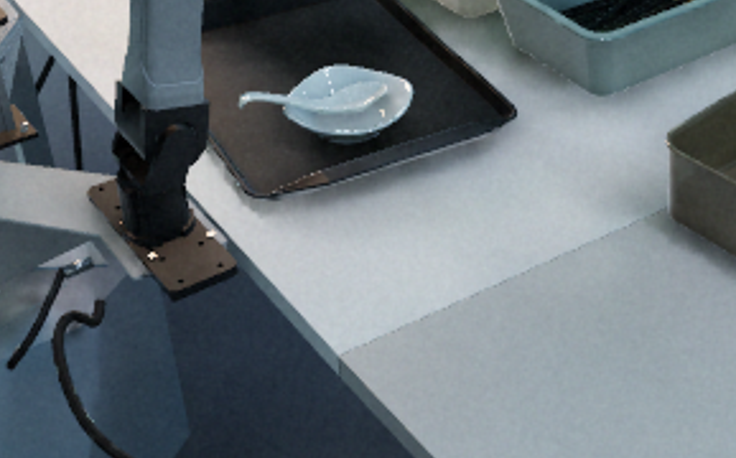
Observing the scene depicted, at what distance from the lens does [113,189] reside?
1321 mm

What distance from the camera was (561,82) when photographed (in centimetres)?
145.3

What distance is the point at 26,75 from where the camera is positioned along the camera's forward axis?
228.0 cm

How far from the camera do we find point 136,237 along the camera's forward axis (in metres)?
1.24

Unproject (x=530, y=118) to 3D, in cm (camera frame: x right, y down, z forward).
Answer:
(17.4, -11.8, 139.8)

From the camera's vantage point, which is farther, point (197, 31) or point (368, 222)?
point (368, 222)

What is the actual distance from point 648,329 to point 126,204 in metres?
0.49

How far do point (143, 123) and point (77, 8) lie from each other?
21.38 inches

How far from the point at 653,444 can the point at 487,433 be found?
0.426ft

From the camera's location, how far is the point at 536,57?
1488mm

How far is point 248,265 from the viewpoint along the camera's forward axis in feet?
4.08

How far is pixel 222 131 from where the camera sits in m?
1.40

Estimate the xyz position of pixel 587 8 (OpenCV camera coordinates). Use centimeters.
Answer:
(25.9, -26.0, 155.0)

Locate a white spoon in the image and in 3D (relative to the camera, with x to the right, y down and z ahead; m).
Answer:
(370,90), at (0.003, -0.149, 1.416)

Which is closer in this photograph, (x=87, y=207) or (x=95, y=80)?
(x=87, y=207)

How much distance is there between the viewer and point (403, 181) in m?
1.32

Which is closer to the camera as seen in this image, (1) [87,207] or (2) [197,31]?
(2) [197,31]

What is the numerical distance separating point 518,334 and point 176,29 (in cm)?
39.4
